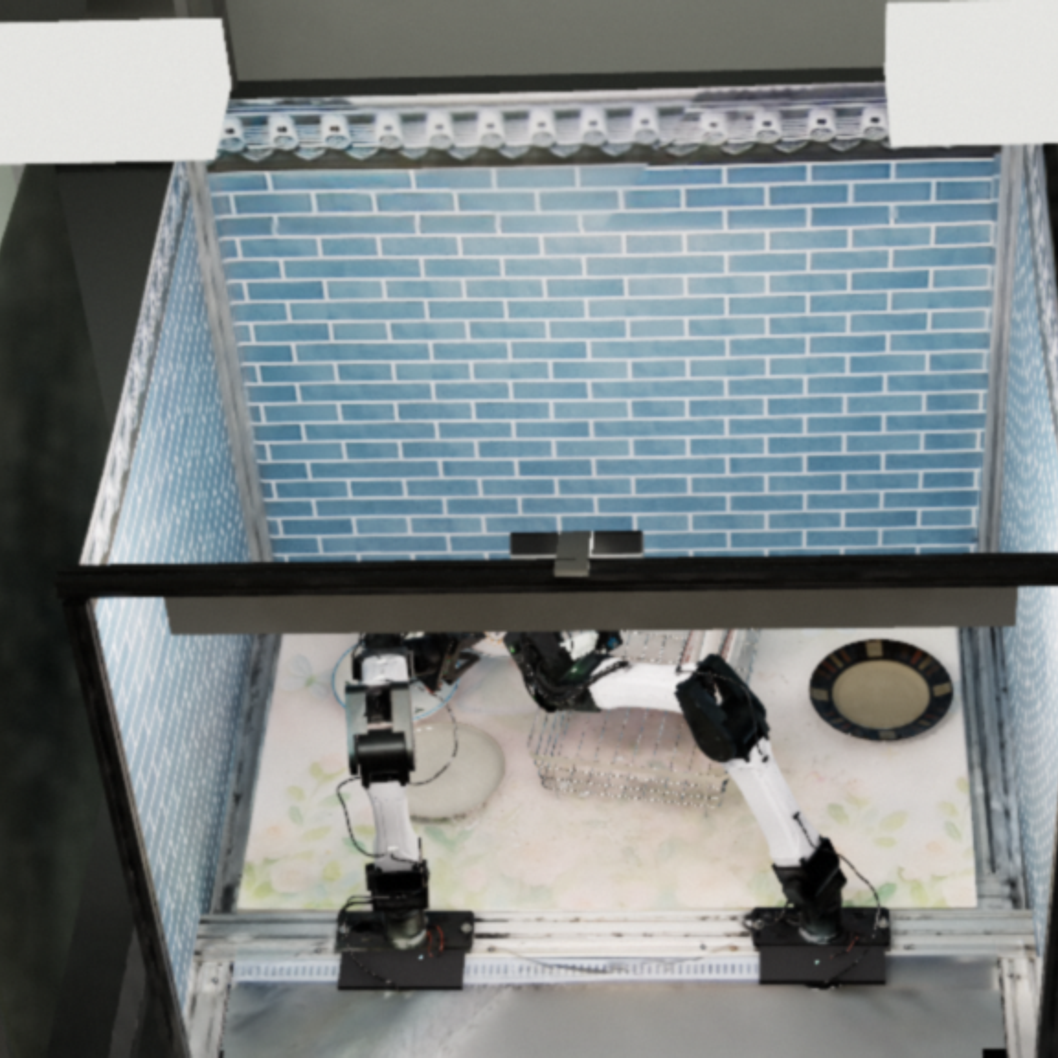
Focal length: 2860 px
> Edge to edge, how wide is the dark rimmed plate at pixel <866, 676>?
0.23 m.
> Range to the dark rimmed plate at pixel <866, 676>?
4.59 m.
